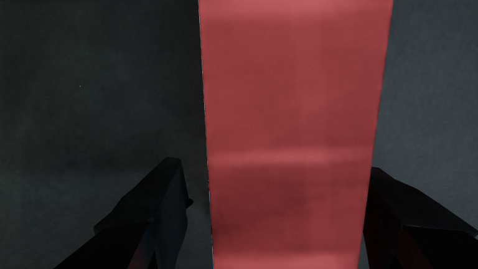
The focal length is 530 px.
Q: Lateral offset, tool tip to the spot at (462,48)?
1: left by 0.07 m
2: right by 0.07 m
A: 2
Q: Lateral offset, tool tip to the spot at (464,33)?
1: right by 0.07 m
2: left by 0.07 m
A: 1
Q: Lateral offset, tool tip to the spot at (73,115)?
1: right by 0.07 m
2: left by 0.07 m
A: 2
Q: How far ahead of the fingertips is the spot at (73,115), measured along the gripper's pointing direction?
1: 0.05 m
2: 0.03 m
A: 1
Q: How much further along its pointing direction must the tool tip go to reach the level of the spot at (462,48)?
1: 0.05 m
2: 0.10 m
A: 1
